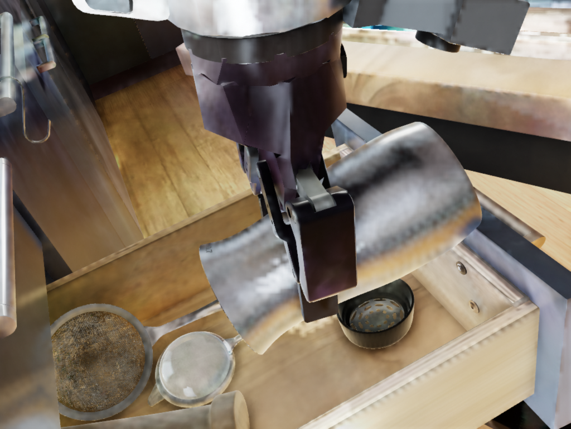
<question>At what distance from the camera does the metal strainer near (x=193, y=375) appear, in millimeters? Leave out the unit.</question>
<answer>458</answer>
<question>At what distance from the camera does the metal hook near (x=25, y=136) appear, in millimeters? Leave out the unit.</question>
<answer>541</answer>
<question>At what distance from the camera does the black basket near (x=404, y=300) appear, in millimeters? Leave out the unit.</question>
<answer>480</answer>
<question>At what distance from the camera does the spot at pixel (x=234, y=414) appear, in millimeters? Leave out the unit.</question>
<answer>403</answer>
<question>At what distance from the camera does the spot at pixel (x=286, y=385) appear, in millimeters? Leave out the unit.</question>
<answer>457</answer>
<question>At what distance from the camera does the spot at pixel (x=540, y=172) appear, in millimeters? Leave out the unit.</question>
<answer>531</answer>
